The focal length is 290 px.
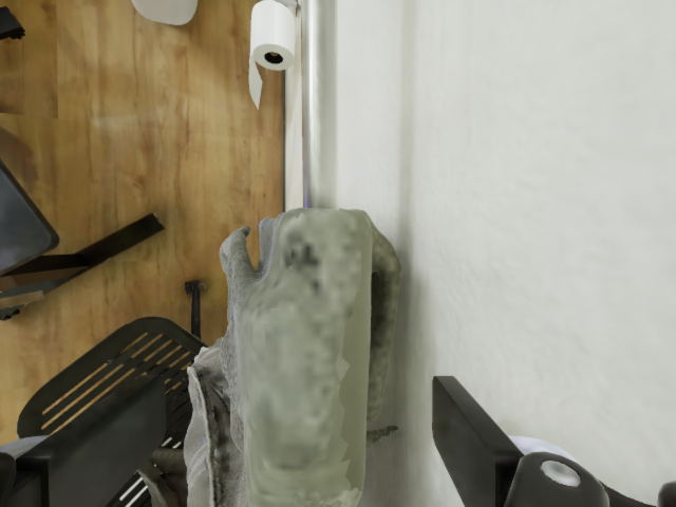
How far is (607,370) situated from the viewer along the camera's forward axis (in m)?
0.084

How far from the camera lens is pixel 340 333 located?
118mm

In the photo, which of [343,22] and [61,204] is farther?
[61,204]

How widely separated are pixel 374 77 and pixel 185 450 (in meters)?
0.603

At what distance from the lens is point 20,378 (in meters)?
1.017

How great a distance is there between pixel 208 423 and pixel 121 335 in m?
0.431

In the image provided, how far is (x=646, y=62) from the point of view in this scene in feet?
0.249

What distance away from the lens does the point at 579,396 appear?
92 mm

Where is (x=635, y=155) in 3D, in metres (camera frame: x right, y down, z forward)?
(0.082, -0.027, 0.078)

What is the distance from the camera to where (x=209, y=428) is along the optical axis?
40.6 centimetres

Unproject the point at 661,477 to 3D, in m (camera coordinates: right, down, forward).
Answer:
(0.083, 0.057, 0.073)

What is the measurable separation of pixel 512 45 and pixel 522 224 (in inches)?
2.89

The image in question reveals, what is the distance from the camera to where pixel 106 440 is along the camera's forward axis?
0.069 m

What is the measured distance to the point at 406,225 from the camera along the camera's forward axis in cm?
20.1

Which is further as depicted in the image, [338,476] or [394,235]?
[394,235]

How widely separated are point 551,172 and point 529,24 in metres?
0.060

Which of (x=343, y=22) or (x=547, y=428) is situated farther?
(x=343, y=22)
